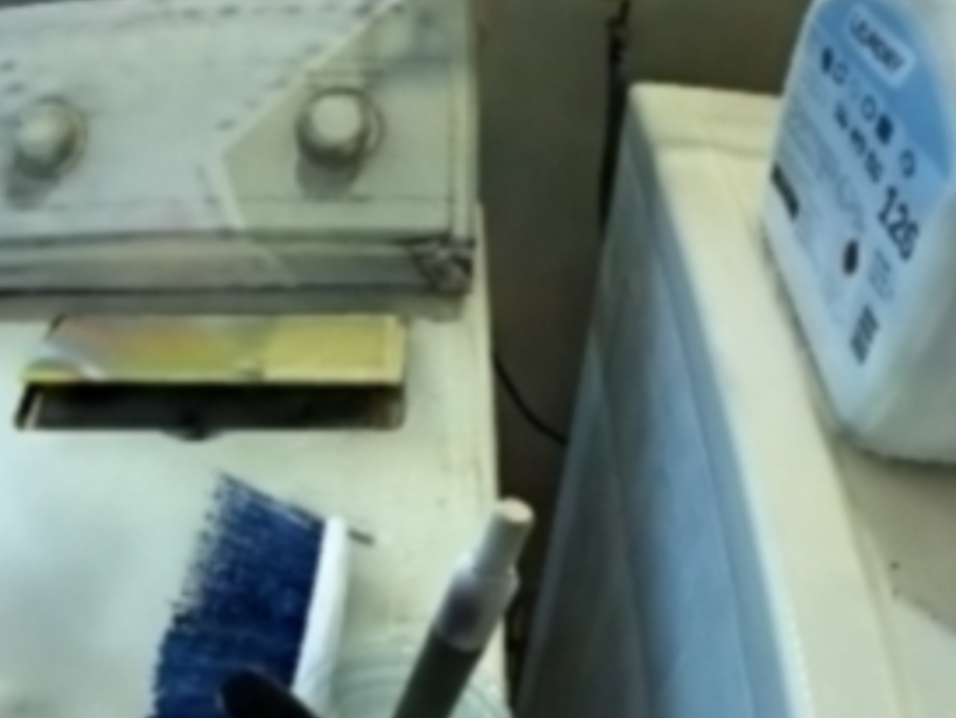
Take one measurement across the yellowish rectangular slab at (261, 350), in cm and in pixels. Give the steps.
Physical span ≈ 21.5 cm
Opposite edges: (39, 350), (405, 350)
Span in pixels = 405 - 39 = 366 px
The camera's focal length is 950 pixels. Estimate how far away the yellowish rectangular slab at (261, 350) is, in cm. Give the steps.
Distance = focal length * physical span / span in pixels = 950 * 21.5 / 366 = 55.8 cm
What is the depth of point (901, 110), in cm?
31.6
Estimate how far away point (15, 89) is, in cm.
54.4
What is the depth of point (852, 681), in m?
0.306
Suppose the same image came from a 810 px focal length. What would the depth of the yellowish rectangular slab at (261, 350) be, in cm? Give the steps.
Distance = focal length * physical span / span in pixels = 810 * 21.5 / 366 = 47.6 cm
